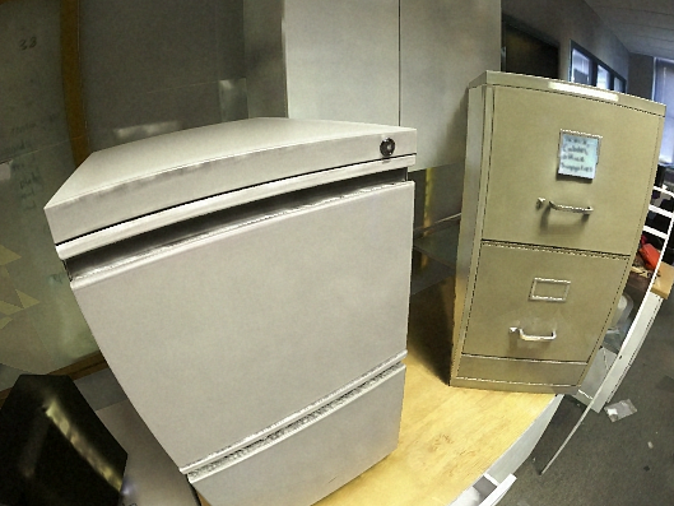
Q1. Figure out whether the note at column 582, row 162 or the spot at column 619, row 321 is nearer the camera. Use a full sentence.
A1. Of the note at column 582, row 162 and the spot at column 619, row 321, the one nearer the lens is the note at column 582, row 162.

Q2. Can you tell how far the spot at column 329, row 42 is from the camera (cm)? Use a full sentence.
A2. The z-distance from the camera to the spot at column 329, row 42 is 77.2 centimeters.

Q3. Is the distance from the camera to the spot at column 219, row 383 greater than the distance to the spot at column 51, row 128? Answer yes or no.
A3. No

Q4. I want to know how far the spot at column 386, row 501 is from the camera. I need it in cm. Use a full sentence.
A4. The camera sees the spot at column 386, row 501 at a depth of 57.6 centimeters.

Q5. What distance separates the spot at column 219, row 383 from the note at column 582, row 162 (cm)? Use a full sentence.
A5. Measured point to point, the spot at column 219, row 383 and the note at column 582, row 162 are 67.7 centimeters apart.

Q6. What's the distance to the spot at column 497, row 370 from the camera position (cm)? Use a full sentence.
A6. From where the picture was taken, the spot at column 497, row 370 is about 77.7 centimeters away.

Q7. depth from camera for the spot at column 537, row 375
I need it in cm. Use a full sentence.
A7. The spot at column 537, row 375 appears at a camera distance of 74.6 centimeters.

